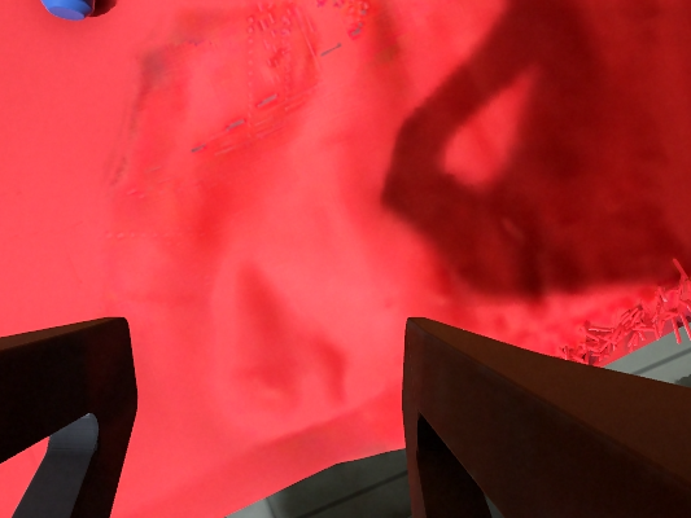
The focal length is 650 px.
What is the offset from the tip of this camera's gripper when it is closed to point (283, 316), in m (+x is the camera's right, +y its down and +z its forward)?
(-0.004, -0.001, 0.061)

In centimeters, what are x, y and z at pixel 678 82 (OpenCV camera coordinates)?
(8.0, -4.3, 15.8)

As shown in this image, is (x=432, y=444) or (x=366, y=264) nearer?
(x=432, y=444)

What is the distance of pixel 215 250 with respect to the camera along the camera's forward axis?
0.499ft

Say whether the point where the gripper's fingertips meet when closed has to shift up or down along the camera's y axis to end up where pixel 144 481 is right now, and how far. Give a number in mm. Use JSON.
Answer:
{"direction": "down", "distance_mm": 38}

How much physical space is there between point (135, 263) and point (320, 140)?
0.173 ft

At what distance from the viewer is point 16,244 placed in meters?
0.151

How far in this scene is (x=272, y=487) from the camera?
0.508 feet

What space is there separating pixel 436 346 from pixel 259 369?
0.300 ft

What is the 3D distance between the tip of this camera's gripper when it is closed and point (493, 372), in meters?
0.048

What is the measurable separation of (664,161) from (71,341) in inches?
5.64

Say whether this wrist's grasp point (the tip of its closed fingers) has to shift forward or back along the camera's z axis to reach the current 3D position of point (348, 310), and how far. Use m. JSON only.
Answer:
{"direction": "forward", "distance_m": 0.061}

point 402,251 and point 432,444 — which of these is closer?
point 432,444

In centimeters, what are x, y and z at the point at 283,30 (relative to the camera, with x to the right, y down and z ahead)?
(-1.5, -5.4, 15.4)

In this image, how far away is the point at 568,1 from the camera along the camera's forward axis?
15.7 cm

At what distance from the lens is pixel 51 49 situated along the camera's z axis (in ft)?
0.506

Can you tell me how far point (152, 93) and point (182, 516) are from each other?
0.333ft

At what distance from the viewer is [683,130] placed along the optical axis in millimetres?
158

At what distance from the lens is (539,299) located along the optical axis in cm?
15.4

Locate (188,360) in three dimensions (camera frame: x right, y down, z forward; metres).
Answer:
(-0.036, 0.023, 0.148)

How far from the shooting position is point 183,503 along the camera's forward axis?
0.495 ft

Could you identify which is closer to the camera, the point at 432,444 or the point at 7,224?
the point at 432,444

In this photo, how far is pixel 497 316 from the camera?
152 mm

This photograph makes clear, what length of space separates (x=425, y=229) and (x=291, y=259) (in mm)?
32

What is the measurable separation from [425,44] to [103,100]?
7.9 cm
